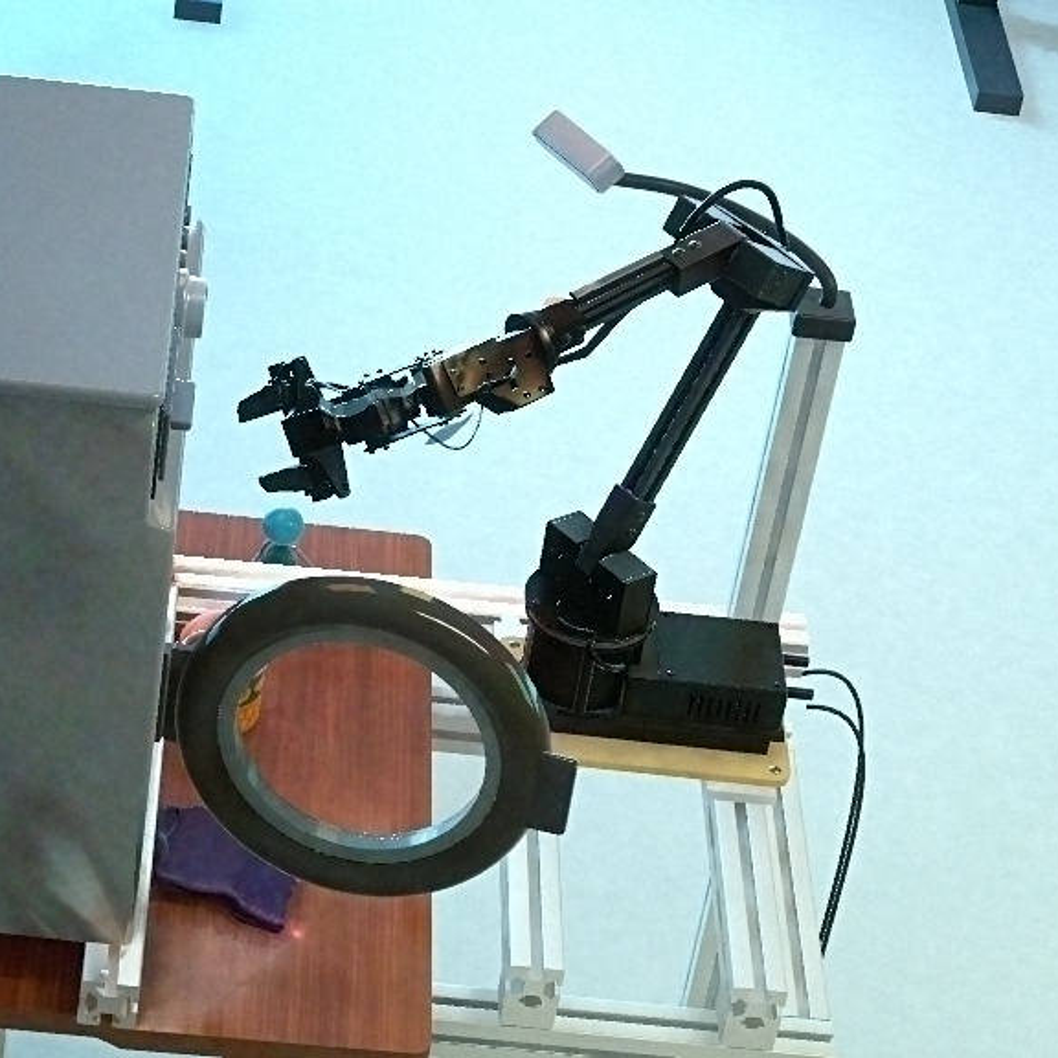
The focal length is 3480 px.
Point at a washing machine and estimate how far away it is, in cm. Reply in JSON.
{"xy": [13, 649], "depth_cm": 219.6}
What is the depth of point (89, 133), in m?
2.333
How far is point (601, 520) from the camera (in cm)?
251.6
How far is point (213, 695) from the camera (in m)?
2.254
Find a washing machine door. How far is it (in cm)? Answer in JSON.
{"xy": [315, 748], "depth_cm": 228.1}
